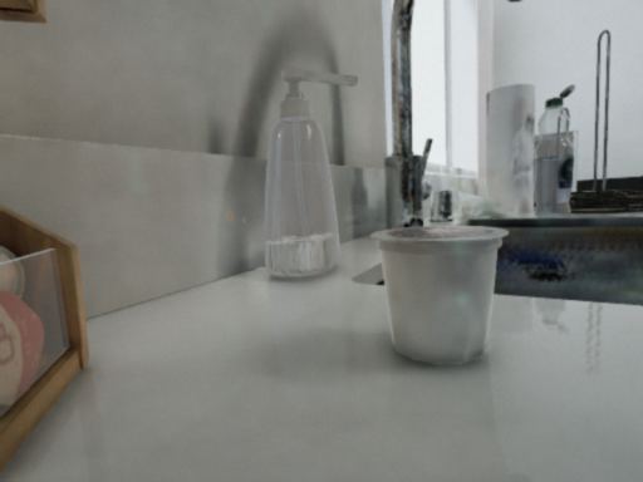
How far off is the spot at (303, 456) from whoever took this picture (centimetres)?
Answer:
9.0
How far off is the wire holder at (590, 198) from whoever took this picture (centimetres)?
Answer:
68.9
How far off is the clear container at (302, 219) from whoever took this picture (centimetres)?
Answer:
28.2
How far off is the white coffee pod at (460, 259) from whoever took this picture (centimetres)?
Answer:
12.2
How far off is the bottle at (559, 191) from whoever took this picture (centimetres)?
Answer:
67.5
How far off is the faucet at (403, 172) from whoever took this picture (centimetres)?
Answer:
48.8
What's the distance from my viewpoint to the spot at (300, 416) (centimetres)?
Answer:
10.6
